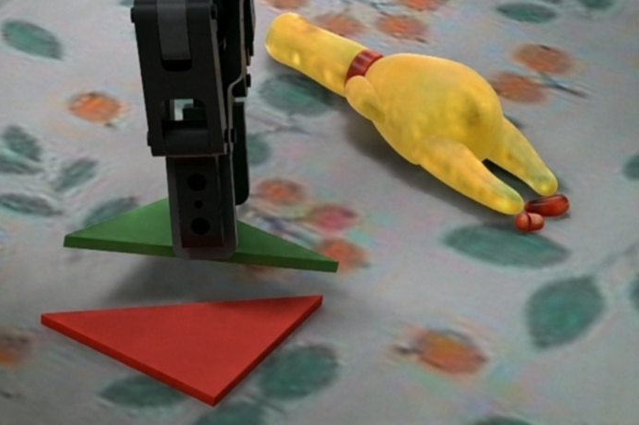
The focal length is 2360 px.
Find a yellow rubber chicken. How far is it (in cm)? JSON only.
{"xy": [441, 113], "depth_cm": 89.9}
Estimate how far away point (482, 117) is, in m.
0.903
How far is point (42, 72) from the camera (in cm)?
94.3
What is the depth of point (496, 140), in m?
0.911
